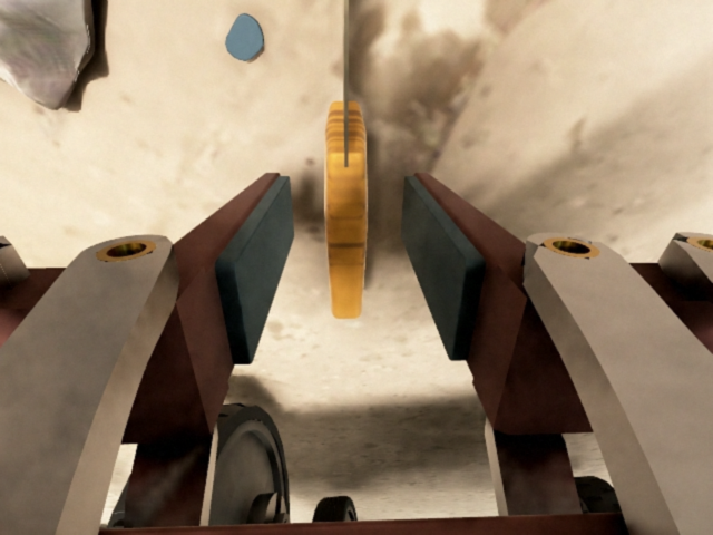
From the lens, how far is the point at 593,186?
159 millimetres

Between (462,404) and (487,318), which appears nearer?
(487,318)

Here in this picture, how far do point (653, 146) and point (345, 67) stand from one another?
144 millimetres

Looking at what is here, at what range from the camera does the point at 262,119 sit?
0.432 feet

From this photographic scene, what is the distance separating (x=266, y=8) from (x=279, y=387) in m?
0.266

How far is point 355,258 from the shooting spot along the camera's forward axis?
138mm

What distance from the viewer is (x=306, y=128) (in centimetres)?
13.5

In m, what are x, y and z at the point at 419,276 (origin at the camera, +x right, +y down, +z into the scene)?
(0.015, 0.002, 0.085)

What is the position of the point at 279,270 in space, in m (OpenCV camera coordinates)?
(-0.019, 0.001, 0.085)

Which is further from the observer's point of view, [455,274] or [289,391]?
[289,391]

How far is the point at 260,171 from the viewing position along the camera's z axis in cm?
14.7

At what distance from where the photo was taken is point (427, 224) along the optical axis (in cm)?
7.6

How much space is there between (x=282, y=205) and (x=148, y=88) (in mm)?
77

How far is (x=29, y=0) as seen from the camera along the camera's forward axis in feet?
0.303

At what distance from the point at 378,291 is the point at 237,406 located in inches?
5.33

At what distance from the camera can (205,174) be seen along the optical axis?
14.7 cm

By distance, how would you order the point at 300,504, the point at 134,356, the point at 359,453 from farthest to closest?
the point at 300,504, the point at 359,453, the point at 134,356
